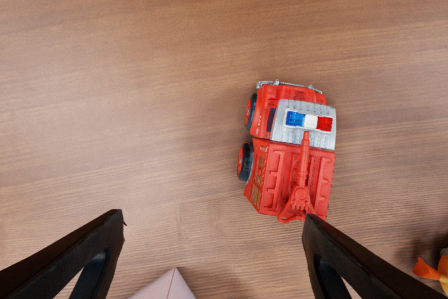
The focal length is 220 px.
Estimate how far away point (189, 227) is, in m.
0.206
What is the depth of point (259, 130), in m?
0.161
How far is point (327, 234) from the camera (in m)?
0.072
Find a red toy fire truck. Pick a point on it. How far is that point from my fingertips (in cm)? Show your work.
Where the fingertips would meet: pixel (210, 224), depth: about 9.1 cm
Red toy fire truck: pixel (287, 121), depth: about 13.5 cm
Ahead = object depth - fingertip depth = 13.5 - 9.1 = 4.4 cm
Right of the fingertips: about 4.6 cm
Down from the fingertips: about -4.2 cm
Total distance = sqrt(ahead^2 + right^2 + down^2) = sqrt(4.4^2 + 4.6^2 + (-4.2)^2) = 7.6 cm
